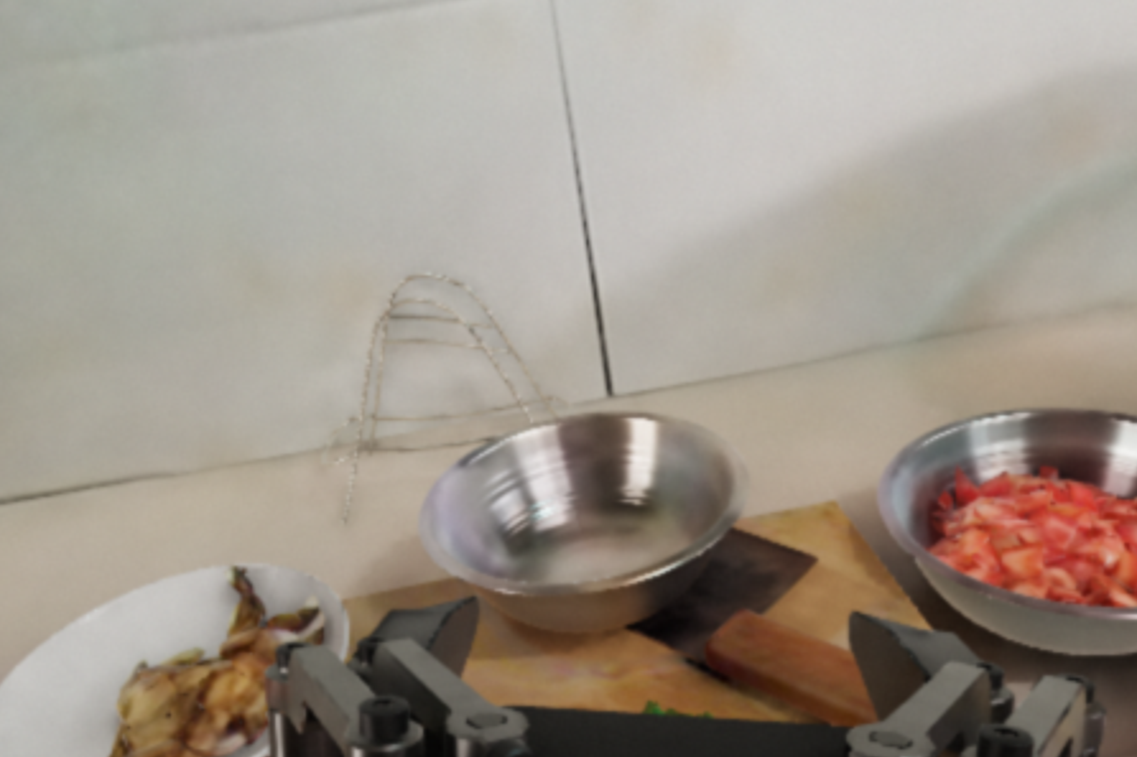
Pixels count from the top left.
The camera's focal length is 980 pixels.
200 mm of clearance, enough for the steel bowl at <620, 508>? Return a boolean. true
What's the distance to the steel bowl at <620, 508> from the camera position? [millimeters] 559 mm
